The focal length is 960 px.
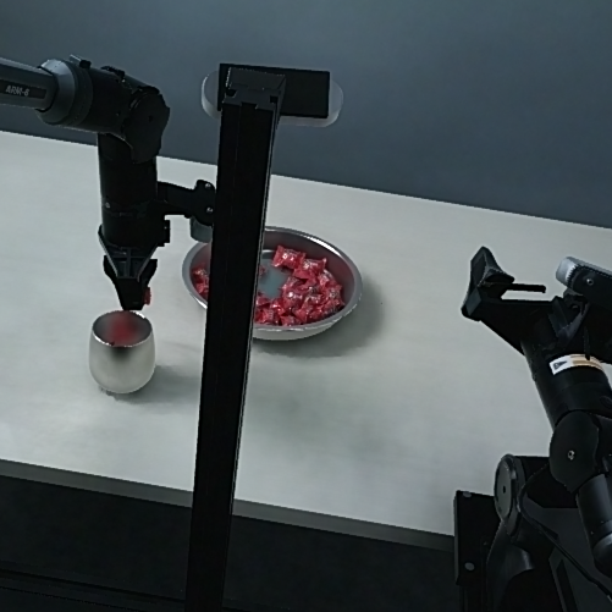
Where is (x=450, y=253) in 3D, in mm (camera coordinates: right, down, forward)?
(209, -76, 1400)

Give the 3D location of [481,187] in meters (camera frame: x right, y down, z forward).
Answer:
(0.331, -0.222, 1.819)

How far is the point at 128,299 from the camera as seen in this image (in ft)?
3.373

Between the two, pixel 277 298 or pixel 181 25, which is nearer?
pixel 277 298

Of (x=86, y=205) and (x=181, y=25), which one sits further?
(x=181, y=25)

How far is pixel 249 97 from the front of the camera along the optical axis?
1.840 feet

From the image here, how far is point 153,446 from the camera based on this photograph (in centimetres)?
101.6

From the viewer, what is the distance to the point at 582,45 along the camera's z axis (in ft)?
5.375

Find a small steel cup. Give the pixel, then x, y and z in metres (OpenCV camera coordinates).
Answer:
(108, 367), at (-0.216, 0.067, 1.042)

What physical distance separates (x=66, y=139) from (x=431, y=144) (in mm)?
698

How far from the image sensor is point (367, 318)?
4.094 ft

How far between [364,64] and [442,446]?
33.71 inches

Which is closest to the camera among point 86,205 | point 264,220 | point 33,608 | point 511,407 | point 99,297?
point 264,220

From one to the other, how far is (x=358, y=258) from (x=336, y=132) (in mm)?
494

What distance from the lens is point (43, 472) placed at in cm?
98.0

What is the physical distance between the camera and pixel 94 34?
1721mm

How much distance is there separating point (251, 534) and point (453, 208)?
792 millimetres

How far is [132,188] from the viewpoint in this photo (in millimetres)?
935
